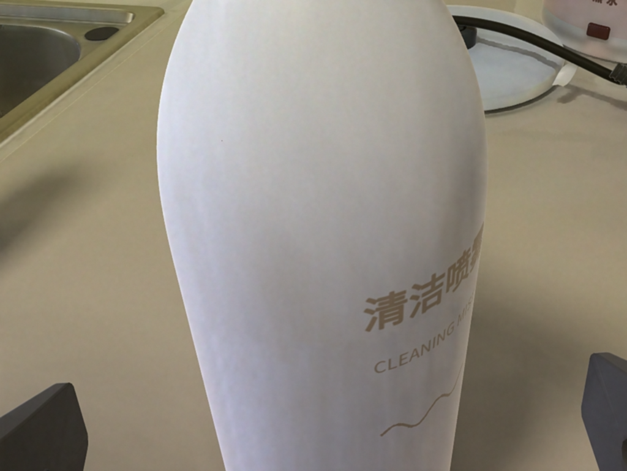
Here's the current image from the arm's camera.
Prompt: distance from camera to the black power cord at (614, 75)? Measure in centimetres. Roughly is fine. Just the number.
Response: 38

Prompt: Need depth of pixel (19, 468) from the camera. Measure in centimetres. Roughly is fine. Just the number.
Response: 9

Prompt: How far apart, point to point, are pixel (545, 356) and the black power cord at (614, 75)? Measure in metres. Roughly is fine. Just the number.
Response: 0.21

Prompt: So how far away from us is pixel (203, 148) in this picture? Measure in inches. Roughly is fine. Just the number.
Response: 4

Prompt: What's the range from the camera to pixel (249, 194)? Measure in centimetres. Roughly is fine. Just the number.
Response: 10

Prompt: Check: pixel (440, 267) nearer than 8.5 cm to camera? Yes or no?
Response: no

